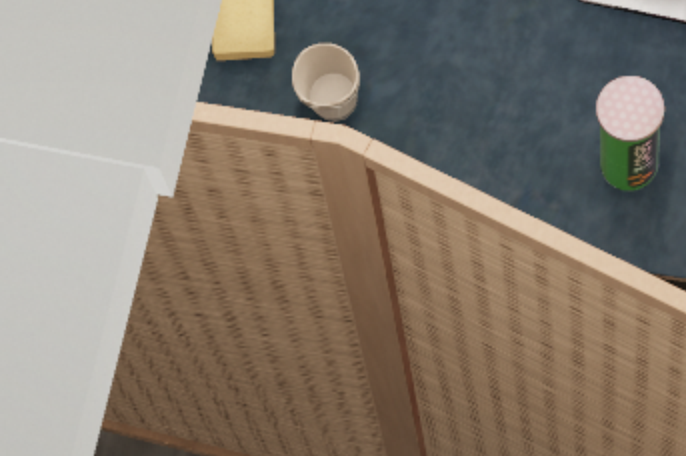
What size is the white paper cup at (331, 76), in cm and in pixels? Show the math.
True size ~ 8.3 cm
Edge pixels: (292, 76), (358, 76)
Size in pixels = 358 - 292 = 66 px
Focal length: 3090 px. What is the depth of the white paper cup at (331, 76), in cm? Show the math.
Distance = focal length * true size / size in pixels = 3090 * 8.3 / 66 = 388.6 cm
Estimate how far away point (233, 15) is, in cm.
378.6
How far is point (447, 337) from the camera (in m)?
3.275
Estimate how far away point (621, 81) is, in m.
3.578
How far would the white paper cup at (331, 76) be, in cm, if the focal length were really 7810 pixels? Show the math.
Distance = focal length * true size / size in pixels = 7810 * 8.3 / 66 = 982.2 cm
